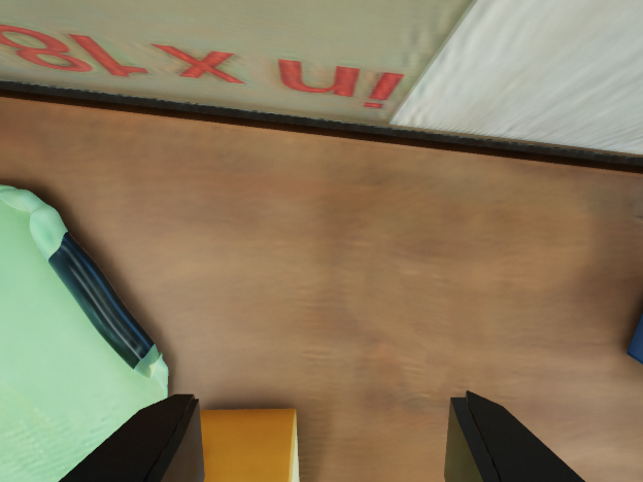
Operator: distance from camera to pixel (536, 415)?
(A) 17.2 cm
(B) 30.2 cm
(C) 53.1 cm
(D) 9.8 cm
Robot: A
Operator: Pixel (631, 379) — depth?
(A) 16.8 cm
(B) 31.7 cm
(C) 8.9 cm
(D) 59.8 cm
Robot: A
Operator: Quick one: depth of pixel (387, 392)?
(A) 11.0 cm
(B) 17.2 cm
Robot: B
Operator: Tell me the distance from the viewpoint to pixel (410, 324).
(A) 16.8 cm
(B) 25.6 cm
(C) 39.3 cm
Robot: A
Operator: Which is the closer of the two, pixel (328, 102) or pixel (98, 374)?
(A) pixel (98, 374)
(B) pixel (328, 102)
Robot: B
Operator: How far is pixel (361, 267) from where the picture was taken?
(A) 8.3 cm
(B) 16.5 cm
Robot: B
